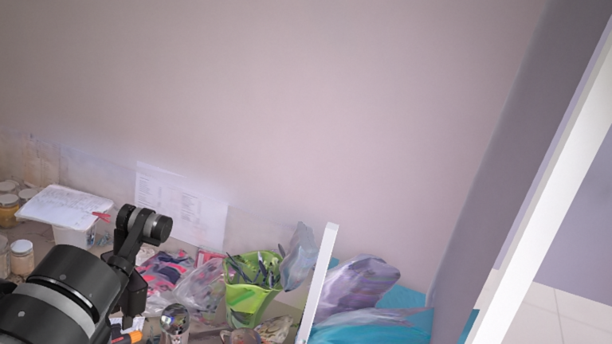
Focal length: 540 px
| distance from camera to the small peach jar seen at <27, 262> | 1.473 metres |
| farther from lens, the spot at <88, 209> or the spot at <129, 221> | The spot at <88, 209> |
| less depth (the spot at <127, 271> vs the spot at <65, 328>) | The spot at <65, 328> |
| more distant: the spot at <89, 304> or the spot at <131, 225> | The spot at <131, 225> |
